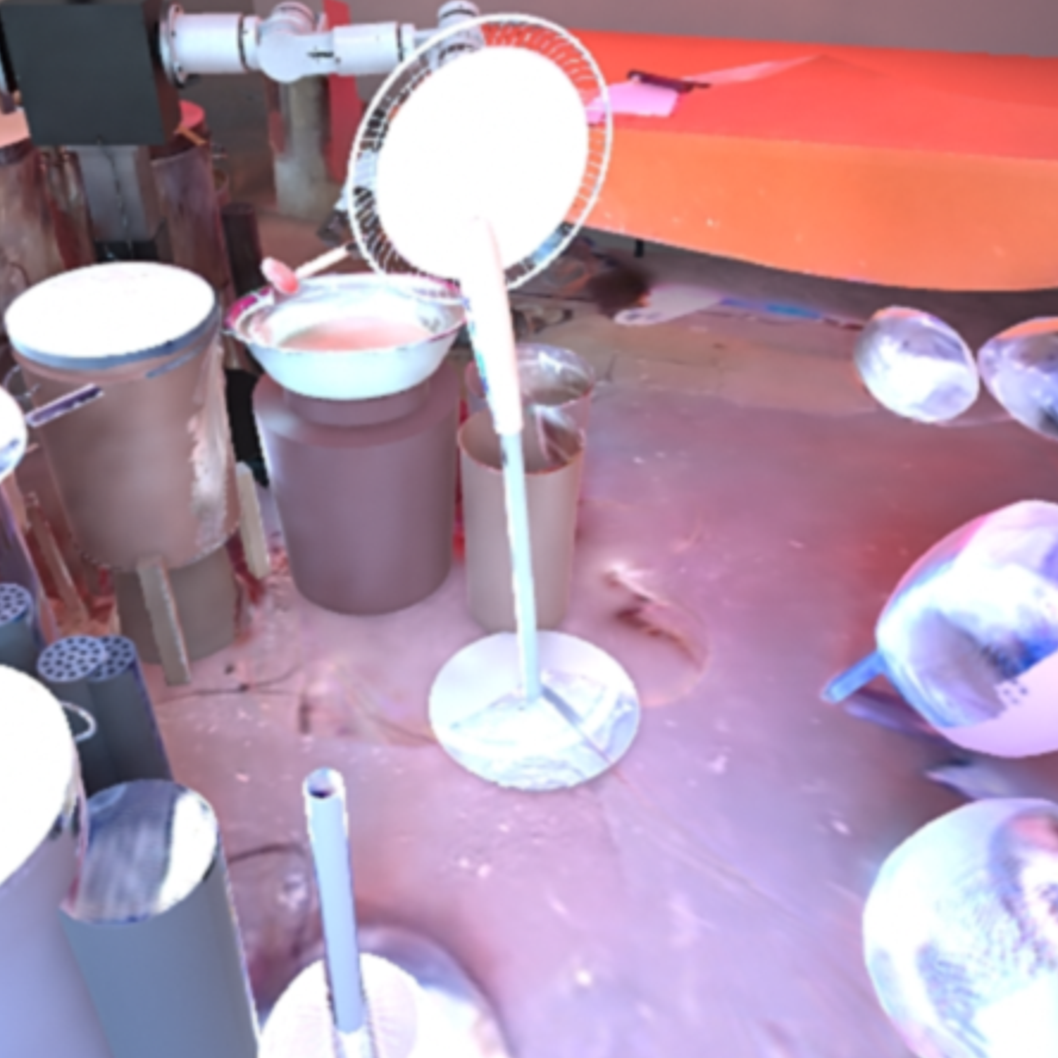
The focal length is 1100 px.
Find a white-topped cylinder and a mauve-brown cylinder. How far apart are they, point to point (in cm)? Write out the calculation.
White-topped cylinder: pixel (165, 537), depth: about 225.0 cm
Mauve-brown cylinder: pixel (349, 527), depth: about 240.7 cm
Difference in the image plane: about 35.8 cm
Depth difference = 240.7 - 225.0 = 15.7 cm
Straight-line distance = sqrt(difference in the image plane^2 + depth difference^2) = sqrt(35.8^2 + 15.7^2) = 39.1 cm
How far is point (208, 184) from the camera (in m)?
3.12
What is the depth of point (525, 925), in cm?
194.1
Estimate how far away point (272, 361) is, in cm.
222.0
